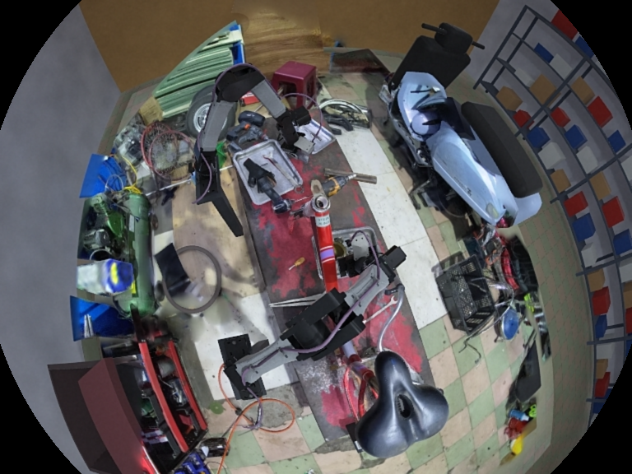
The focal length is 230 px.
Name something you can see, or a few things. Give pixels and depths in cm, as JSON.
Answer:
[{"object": "green air compressor", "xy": [119, 224], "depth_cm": 94.7}]

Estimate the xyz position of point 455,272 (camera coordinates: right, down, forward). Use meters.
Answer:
(1.017, 0.261, 1.450)

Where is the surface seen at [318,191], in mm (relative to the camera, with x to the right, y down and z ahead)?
(5, -109, 543)

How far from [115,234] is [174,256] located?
0.43 meters

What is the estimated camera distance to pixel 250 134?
1102 millimetres

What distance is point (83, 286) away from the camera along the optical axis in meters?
0.70

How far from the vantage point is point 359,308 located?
0.40m

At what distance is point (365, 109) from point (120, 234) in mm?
2142

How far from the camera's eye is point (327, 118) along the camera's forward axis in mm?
1754

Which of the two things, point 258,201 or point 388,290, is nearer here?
point 388,290

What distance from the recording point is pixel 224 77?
19.35 inches

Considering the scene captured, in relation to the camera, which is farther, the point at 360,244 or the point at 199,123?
the point at 199,123

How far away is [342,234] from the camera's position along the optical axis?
3.266 ft

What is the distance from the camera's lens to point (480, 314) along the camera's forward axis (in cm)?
127.8

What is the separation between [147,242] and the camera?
3.746ft

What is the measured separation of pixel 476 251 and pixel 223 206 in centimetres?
172.7

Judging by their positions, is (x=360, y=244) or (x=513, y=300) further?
(x=513, y=300)

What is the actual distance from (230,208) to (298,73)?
1179 millimetres
